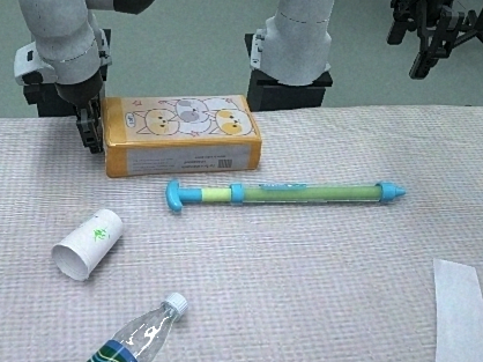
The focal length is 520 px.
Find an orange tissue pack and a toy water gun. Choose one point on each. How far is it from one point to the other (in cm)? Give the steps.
Orange tissue pack: pixel (184, 127), depth ≈ 90.8 cm
Toy water gun: pixel (364, 189), depth ≈ 88.6 cm
Gap across the image ≈ 32.5 cm
Depth gap = 90.8 - 88.6 = 2.2 cm
Total distance = √(gap across the image² + depth gap²) = √(32.5² + 2.2²) = 32.6 cm
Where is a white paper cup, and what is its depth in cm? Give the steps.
Location: (84, 239)
Opposite edges: (61, 271), (117, 215)
Size in pixels = √((117 - 61)² + (271 - 215)²) = 79 px
Physical size ≈ 11.5 cm
Distance = focal length × physical size / size in pixels = 520 × 11.5 / 79 = 75.7 cm
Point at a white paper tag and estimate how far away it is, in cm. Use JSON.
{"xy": [457, 283], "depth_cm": 78.8}
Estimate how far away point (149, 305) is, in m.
0.735
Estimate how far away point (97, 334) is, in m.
0.699
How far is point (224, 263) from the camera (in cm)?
79.6
